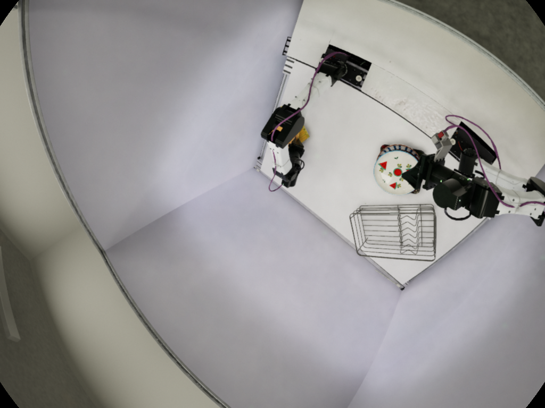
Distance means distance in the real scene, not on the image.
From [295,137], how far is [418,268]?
922 millimetres

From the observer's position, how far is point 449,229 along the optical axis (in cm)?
77.9

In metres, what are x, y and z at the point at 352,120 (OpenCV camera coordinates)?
(0.343, -0.359, 0.881)

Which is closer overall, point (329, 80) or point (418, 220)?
point (329, 80)

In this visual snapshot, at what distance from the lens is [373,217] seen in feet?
3.385

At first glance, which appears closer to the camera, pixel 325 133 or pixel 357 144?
pixel 357 144

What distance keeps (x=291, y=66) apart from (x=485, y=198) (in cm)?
96.9

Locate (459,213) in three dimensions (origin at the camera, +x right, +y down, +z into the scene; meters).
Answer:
(0.795, 0.042, 0.725)

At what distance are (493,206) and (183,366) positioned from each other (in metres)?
1.077

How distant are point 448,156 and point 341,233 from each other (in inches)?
27.87

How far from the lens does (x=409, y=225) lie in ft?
3.009

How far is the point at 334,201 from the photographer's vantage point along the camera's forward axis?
1143 mm

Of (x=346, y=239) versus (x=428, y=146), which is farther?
(x=346, y=239)

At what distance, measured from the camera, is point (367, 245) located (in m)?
1.127

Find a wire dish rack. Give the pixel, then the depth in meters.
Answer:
[432, 207], 0.759 meters

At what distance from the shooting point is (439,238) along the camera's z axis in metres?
0.832

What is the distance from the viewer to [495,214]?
341 millimetres

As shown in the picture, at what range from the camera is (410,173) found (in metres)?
0.551
